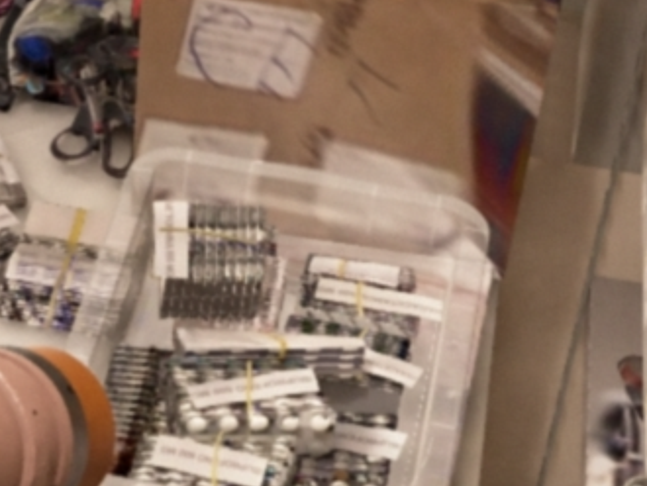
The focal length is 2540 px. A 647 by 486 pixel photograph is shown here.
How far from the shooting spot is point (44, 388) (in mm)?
1029

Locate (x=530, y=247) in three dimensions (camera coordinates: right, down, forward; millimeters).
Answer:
(178, 4, 2201)

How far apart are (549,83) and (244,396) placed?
64.6 centimetres

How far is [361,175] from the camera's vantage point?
1.916 m

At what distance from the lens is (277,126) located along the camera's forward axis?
189.5 centimetres

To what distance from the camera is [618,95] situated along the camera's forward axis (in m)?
2.093

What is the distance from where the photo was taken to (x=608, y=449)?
6.692ft

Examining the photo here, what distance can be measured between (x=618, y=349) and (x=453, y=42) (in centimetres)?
41.3

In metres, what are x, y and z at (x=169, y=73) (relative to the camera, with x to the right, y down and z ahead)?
(-0.114, -0.125, 1.876)

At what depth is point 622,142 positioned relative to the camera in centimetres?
210.4

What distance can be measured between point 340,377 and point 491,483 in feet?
2.046

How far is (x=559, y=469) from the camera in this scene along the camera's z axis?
235.5 cm

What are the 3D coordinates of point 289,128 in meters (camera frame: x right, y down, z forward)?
(-0.026, -0.085, 1.895)

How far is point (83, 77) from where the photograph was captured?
6.684 ft

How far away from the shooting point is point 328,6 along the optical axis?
1826 mm
